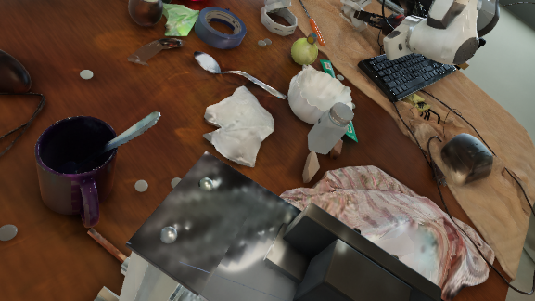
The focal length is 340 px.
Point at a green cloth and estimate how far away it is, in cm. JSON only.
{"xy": [175, 14], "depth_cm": 73.8}
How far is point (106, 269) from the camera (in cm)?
41.9
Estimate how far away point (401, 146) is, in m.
0.798
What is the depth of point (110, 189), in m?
0.472
